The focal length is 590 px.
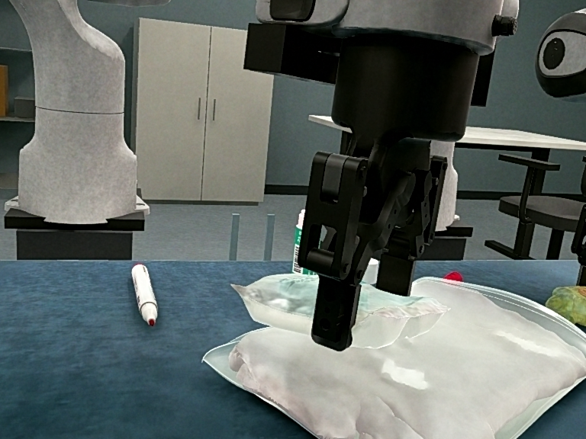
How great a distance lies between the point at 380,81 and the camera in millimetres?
295

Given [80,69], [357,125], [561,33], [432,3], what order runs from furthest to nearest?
[80,69], [561,33], [357,125], [432,3]

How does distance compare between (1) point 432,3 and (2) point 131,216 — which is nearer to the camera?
(1) point 432,3

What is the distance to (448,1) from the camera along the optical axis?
0.278m

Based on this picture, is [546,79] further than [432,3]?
Yes

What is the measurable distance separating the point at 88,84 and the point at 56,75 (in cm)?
3.8

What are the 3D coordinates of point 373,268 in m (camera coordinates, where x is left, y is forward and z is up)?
(-0.090, 0.656, -0.055)

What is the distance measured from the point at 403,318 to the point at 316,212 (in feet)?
0.280

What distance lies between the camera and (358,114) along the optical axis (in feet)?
0.998

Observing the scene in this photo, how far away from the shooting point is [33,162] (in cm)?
75.6

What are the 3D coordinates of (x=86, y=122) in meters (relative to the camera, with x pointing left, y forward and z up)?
(0.258, 0.738, 0.122)

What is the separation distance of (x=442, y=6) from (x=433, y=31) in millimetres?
12

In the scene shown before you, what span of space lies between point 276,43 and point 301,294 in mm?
146

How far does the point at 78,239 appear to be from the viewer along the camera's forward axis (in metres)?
0.757

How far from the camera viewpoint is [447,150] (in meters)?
0.888

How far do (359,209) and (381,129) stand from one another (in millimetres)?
45

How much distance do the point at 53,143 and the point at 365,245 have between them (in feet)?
1.847

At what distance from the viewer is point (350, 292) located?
12.12 inches

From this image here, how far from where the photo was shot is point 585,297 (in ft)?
1.994

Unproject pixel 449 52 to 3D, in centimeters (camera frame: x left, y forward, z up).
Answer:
(-7.7, 29.1, 8.2)

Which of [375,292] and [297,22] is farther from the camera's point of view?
[375,292]

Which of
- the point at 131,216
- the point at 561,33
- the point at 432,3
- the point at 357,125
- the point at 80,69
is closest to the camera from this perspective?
the point at 432,3

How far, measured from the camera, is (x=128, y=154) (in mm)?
798
